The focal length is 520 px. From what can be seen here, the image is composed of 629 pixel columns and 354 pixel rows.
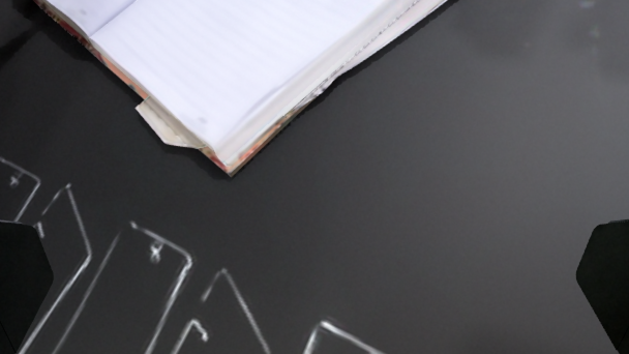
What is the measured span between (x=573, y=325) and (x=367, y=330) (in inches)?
2.81

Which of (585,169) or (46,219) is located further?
(46,219)

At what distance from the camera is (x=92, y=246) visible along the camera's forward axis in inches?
9.96

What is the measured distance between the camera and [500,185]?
213mm

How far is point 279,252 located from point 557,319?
0.360 ft

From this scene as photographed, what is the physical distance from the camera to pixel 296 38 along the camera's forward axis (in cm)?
27.5

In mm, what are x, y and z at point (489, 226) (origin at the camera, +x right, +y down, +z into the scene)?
(69, 19, 205)

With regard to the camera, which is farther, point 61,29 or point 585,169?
point 61,29

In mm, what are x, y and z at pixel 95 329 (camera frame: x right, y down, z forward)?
(-97, 68, 228)

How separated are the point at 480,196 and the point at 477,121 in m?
0.04

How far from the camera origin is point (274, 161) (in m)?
0.25

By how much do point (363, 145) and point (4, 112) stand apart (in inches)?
9.50

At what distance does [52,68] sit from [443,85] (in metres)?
0.26

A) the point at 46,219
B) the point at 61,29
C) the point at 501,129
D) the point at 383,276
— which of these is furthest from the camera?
the point at 61,29

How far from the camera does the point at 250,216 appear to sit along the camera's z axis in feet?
0.78

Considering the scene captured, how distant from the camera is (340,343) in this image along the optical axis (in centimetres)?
19.6

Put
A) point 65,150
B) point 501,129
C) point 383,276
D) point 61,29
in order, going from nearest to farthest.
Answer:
point 383,276 → point 501,129 → point 65,150 → point 61,29

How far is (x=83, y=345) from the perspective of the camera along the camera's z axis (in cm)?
22.5

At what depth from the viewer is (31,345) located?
9.14 inches

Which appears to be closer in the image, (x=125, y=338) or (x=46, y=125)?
(x=125, y=338)

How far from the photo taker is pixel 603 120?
0.709ft

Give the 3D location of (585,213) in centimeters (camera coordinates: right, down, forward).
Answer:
(10.3, 1.4, 19.8)

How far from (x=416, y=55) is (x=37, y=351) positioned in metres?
0.23
